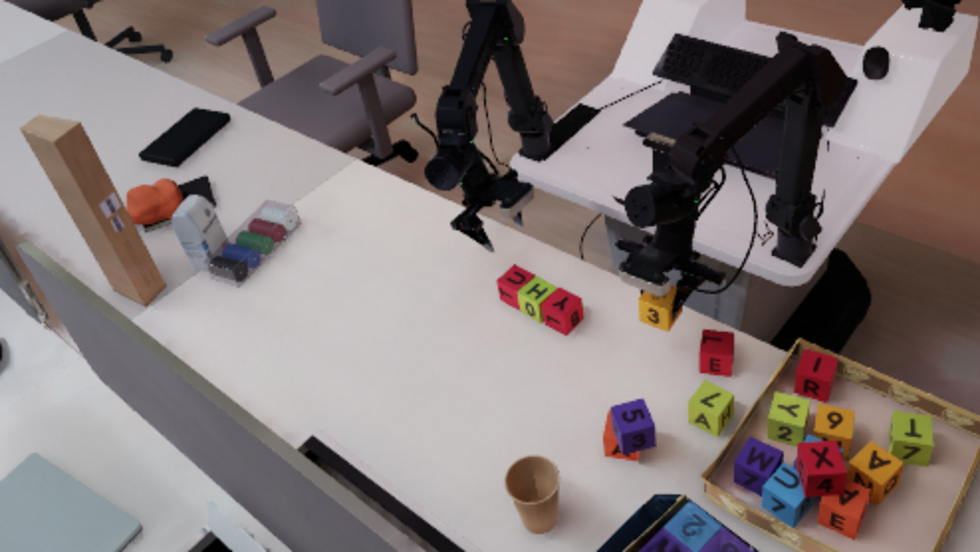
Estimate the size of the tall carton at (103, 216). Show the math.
Physical span ≈ 41.2 cm
Endpoints: (44, 115), (152, 301)
Span in pixels = √((152 - 44)² + (301 - 115)²) = 215 px
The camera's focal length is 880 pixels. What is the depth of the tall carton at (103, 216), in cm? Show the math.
Distance from the camera = focal length · physical span / span in pixels = 880 · 41.2 / 215 = 168.6 cm
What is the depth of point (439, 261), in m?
1.704
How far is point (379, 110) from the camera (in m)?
2.569
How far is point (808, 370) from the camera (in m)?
1.318
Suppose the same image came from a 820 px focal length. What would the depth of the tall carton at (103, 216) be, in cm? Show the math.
Distance from the camera = focal length · physical span / span in pixels = 820 · 41.2 / 215 = 157.1 cm
